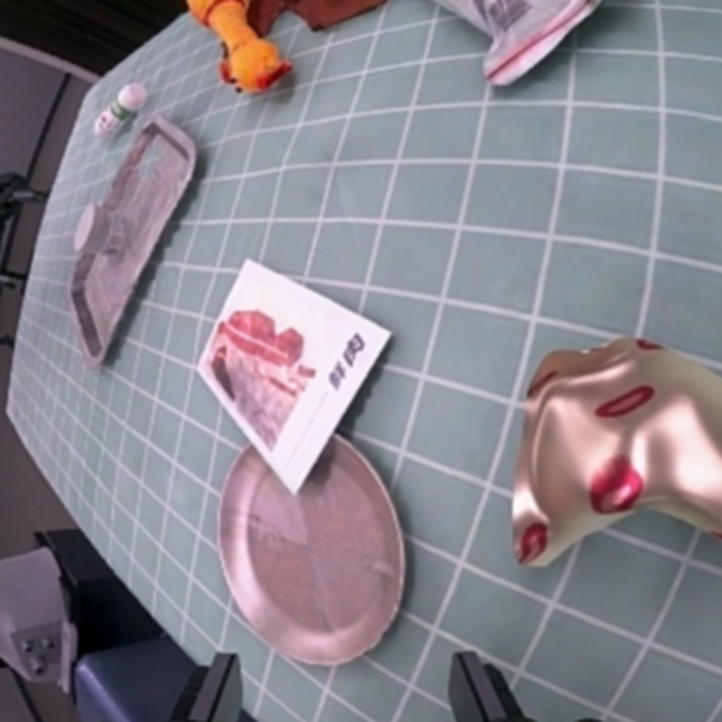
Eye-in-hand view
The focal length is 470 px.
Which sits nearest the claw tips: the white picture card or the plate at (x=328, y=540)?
plate
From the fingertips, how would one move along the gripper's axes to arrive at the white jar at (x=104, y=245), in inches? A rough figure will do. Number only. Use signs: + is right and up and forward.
[-10, +9, +12]
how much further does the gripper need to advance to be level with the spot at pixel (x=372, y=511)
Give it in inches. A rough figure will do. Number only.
4
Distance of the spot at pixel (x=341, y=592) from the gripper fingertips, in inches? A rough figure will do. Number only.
4
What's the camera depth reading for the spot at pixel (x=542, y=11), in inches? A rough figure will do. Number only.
6
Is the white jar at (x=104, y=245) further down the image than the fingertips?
no
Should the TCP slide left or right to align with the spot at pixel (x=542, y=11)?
right
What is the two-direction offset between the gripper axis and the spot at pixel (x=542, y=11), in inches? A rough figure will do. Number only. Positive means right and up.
[+4, +11]
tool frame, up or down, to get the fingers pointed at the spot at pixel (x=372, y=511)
up
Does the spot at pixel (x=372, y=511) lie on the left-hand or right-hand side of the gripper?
right
